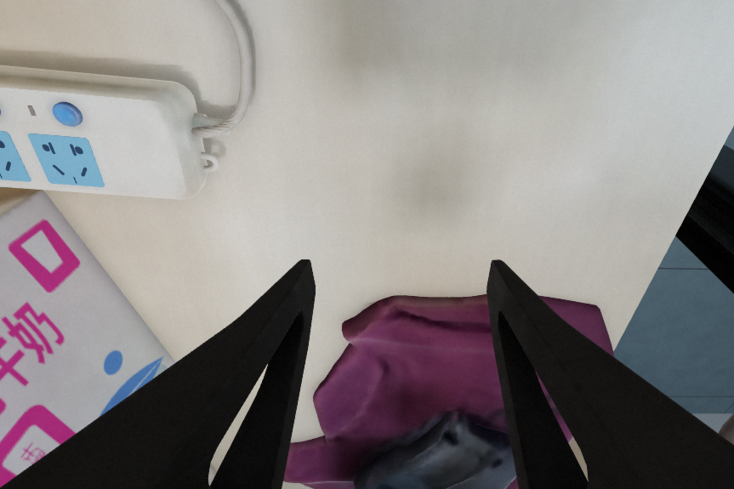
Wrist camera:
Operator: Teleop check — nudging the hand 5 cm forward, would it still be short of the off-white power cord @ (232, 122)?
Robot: yes
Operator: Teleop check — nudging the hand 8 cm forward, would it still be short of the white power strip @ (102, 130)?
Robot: yes
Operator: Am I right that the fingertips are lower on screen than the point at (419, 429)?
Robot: no
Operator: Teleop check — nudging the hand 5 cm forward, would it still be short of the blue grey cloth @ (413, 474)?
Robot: yes
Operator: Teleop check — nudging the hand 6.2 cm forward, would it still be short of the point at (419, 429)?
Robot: yes
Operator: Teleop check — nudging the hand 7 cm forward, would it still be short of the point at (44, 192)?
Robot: yes
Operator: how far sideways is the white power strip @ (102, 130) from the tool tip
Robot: 0.168 m to the left
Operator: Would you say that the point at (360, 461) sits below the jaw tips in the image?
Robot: yes
